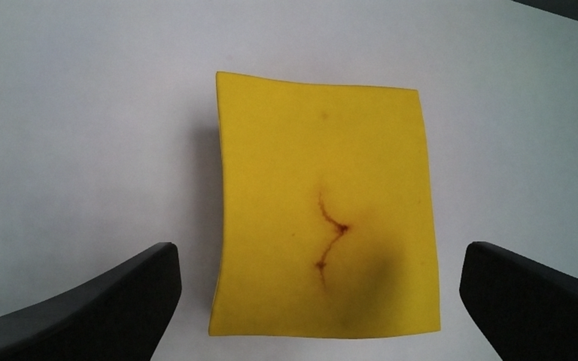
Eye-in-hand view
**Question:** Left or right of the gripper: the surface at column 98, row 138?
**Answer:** Left, that's it.

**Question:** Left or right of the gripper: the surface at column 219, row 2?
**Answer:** Left, that's it.

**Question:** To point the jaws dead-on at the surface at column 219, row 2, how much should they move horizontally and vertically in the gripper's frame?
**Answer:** Aligning the claw with the surface at column 219, row 2 in gripper coordinates takes 0.059 m to the left and 0.114 m up.

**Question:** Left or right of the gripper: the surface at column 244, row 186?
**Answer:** Left, that's it.

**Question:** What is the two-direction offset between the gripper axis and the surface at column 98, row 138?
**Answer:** Go 0.124 m to the left and 0.030 m up.

